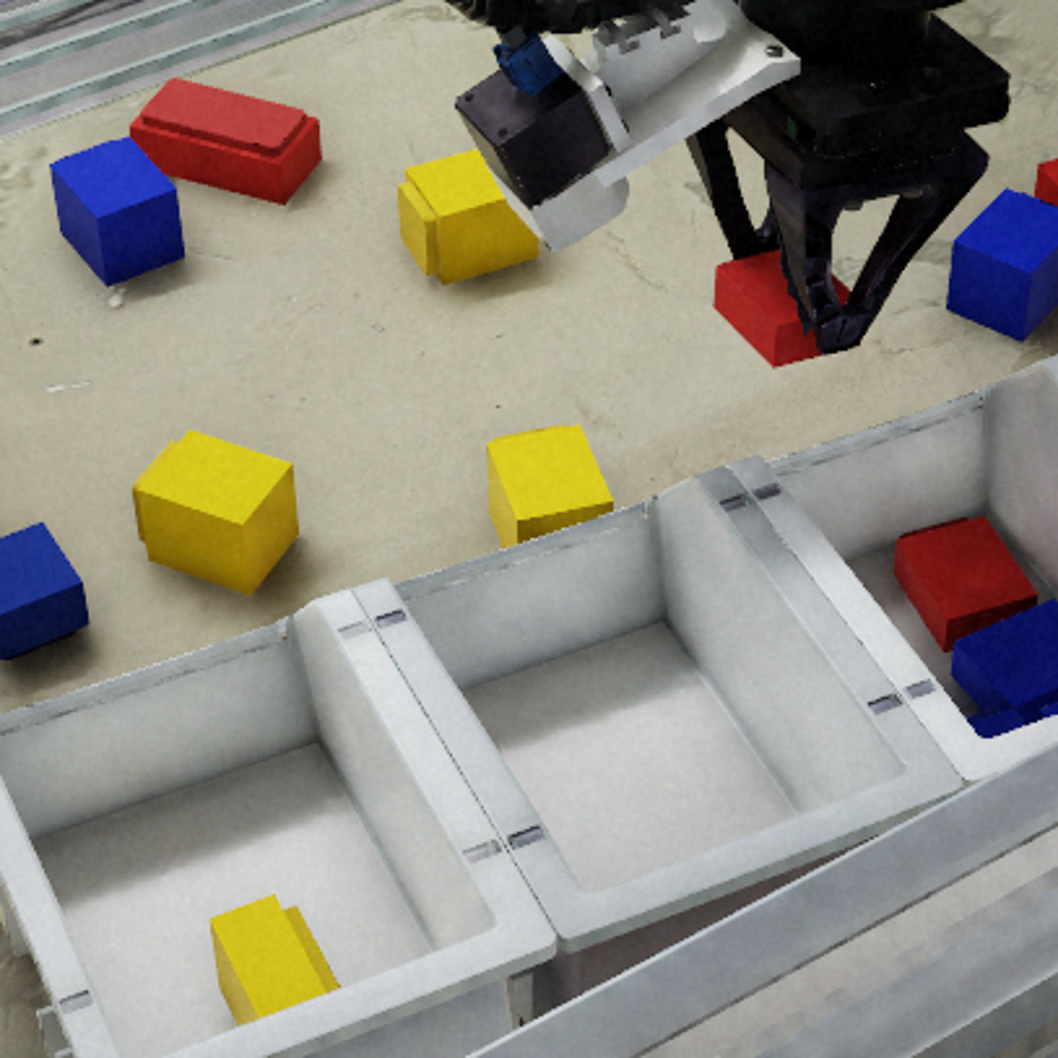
The yellow toy brick at [217, 490] measures 5.7 cm across.
Relative to the camera, the blue toy brick at [29, 573] sits at a depth of 89.2 cm.
Looking through the camera, the yellow toy brick at [217, 490] is about 91.0 cm away.
